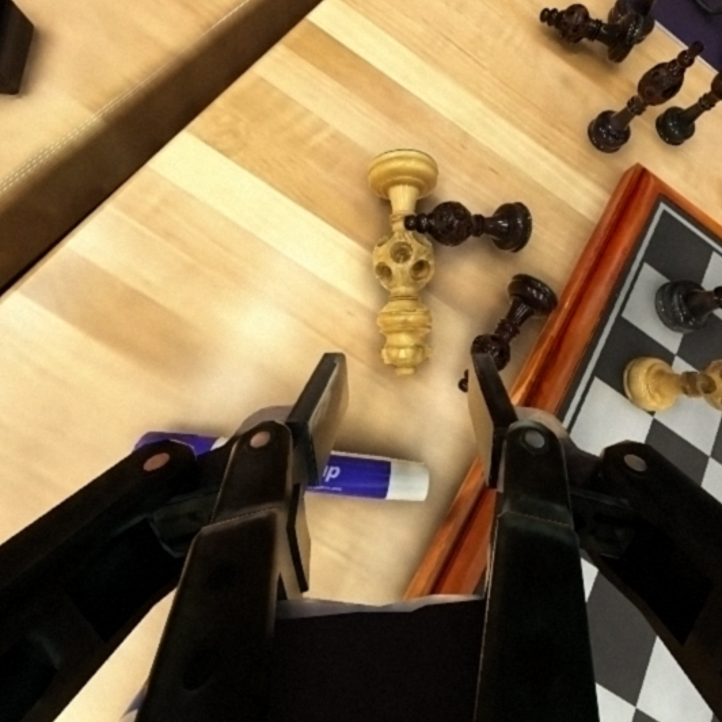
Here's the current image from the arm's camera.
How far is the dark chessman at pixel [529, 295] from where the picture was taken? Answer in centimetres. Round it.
Its depth is about 15 centimetres.
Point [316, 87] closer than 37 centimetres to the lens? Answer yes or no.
yes
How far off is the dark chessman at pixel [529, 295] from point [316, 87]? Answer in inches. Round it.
Straight line: 7 inches.
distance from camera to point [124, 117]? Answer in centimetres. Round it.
Close to 18 centimetres.
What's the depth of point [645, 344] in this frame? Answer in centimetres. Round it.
Approximately 15 centimetres.
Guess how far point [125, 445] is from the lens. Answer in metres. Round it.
Depth: 0.17 metres.
